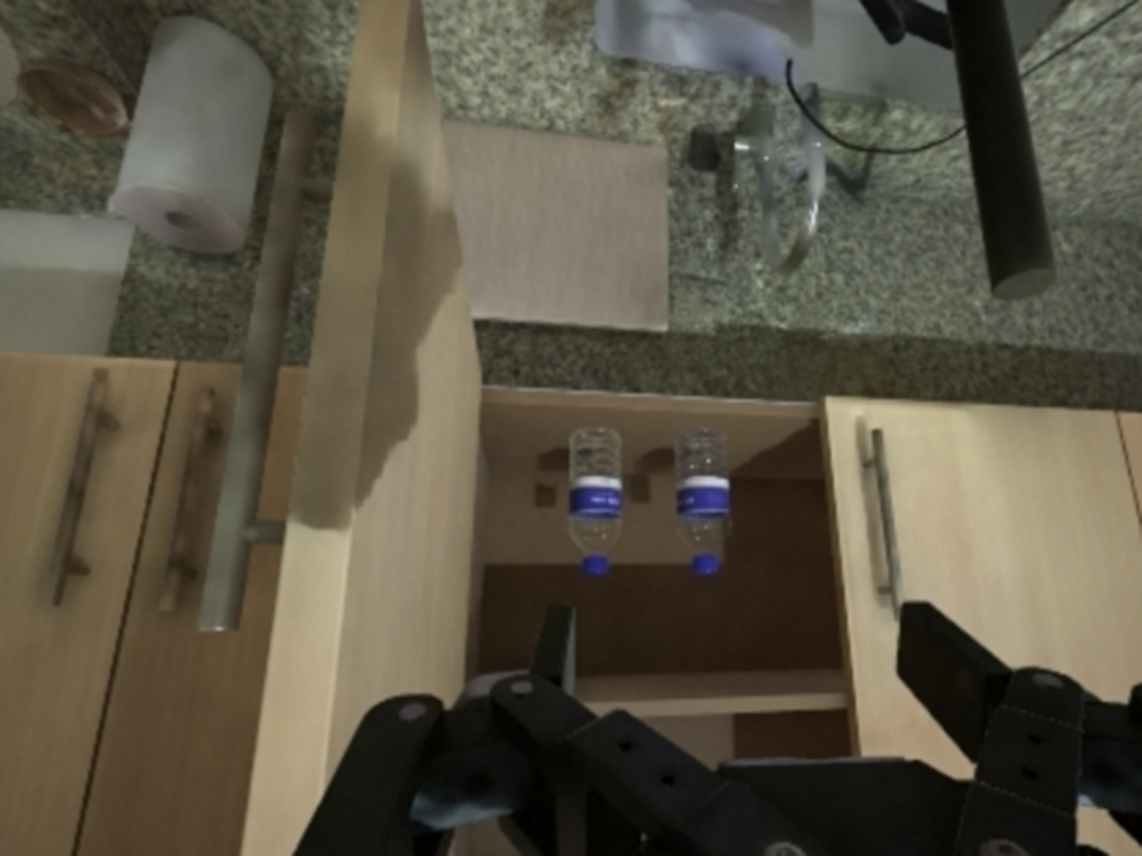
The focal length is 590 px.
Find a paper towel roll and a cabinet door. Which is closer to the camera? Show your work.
Paper towel roll: at (188, 67), depth ≈ 81.5 cm
Cabinet door: at (372, 568), depth ≈ 20.6 cm
Compare the depths: 20.6 < 81.5
Answer: cabinet door
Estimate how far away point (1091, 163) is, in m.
1.12
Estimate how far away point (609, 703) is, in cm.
59.1
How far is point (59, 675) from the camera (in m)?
0.50
